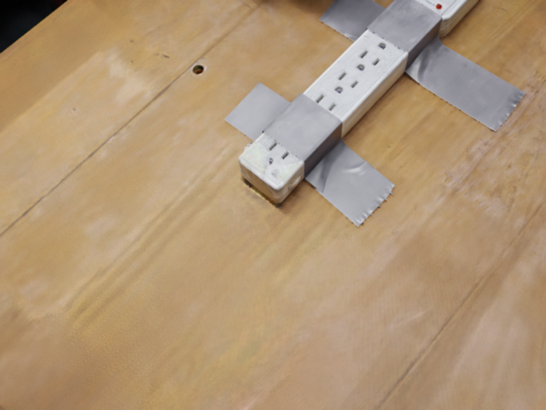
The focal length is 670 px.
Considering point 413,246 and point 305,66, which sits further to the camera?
point 305,66

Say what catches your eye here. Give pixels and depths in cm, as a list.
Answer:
- duct tape (352, 198): 52.9 cm

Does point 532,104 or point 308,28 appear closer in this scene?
point 532,104

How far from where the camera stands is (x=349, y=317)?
19.32 inches

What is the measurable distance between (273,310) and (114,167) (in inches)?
7.05

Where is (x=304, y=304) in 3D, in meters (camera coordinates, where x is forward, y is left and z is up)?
(0.497, -0.023, -0.073)

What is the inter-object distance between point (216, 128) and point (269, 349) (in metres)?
0.192

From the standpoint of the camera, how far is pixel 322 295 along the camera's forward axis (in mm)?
499

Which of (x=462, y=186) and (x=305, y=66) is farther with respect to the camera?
(x=305, y=66)

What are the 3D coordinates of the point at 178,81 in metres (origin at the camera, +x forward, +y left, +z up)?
(0.589, 0.082, 0.107)

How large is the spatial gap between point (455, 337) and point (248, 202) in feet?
0.614

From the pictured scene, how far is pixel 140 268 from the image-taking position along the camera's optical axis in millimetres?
518

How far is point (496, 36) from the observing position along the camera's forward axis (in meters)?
0.588

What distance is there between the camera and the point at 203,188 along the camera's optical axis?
54.4cm

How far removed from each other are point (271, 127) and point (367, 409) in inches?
8.74

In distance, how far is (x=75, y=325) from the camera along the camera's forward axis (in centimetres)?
50.2

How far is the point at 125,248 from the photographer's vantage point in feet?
1.725

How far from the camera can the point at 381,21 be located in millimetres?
567
